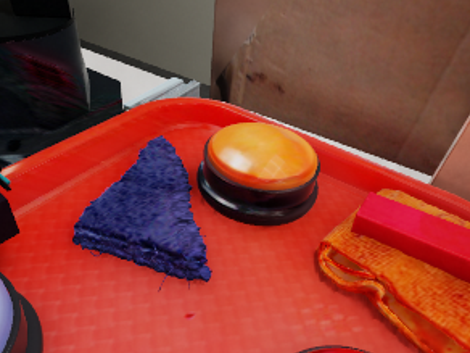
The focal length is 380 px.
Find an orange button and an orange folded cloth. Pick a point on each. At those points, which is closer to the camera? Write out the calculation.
Orange button: pixel (267, 178), depth ≈ 21.4 cm
Orange folded cloth: pixel (414, 294), depth ≈ 18.0 cm
Comparison: 18.0 < 21.4
Closer: orange folded cloth
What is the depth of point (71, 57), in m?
0.264
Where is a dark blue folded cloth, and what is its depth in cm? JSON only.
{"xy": [137, 226], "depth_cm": 19.5}
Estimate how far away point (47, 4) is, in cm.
24.5
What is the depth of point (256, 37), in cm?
33.5
